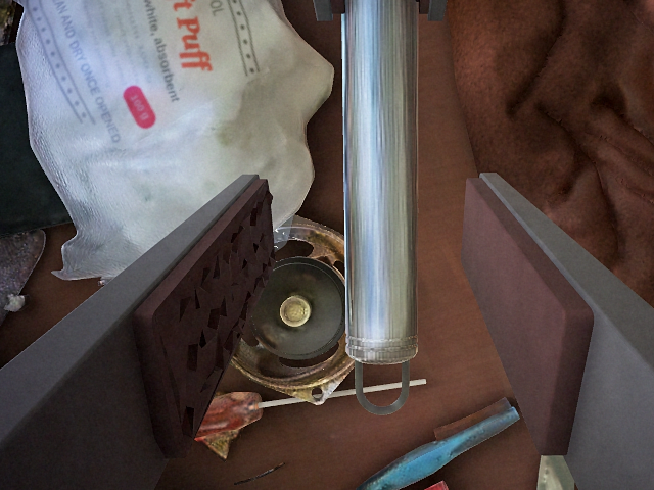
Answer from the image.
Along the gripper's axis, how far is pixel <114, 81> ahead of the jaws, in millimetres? Approx. 113 millimetres.
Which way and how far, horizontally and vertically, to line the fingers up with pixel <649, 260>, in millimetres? Right by 130 millimetres, down by 58 millimetres.
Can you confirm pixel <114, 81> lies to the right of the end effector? Nope.
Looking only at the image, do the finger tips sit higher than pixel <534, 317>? Yep.
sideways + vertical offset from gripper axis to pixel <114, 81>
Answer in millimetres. Left by 107 millimetres, up by 22 millimetres.
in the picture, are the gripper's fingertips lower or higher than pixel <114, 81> Lower.
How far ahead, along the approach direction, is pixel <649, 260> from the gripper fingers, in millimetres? Approx. 105 millimetres.
